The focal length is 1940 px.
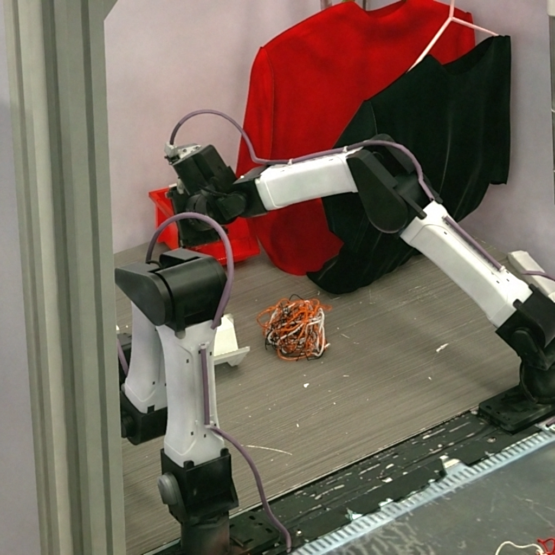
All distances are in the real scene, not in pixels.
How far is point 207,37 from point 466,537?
1054 mm

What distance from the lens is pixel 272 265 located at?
317.0 cm

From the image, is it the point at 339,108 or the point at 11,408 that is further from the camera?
the point at 339,108

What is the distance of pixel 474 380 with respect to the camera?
2.87 metres

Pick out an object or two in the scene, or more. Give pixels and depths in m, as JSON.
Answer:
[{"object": "pink clothes hanger", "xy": [492, 33], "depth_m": 3.033}]

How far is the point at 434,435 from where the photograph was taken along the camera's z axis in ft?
8.99

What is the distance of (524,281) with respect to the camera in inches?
123.22

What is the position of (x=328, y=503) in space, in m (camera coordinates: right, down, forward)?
(0.069, 0.303, 2.598)

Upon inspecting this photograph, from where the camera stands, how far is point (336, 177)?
279.8cm

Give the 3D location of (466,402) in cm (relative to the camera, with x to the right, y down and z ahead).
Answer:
(27.5, 18.2, 281.8)

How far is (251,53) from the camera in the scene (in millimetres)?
3271

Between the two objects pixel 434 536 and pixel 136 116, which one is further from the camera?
pixel 136 116

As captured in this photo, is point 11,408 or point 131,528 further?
point 131,528

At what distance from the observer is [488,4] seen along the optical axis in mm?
3116

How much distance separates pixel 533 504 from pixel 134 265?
65.3cm

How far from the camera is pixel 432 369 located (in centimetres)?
289.6

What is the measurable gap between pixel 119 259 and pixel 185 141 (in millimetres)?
237

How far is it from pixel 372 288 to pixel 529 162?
0.33 metres
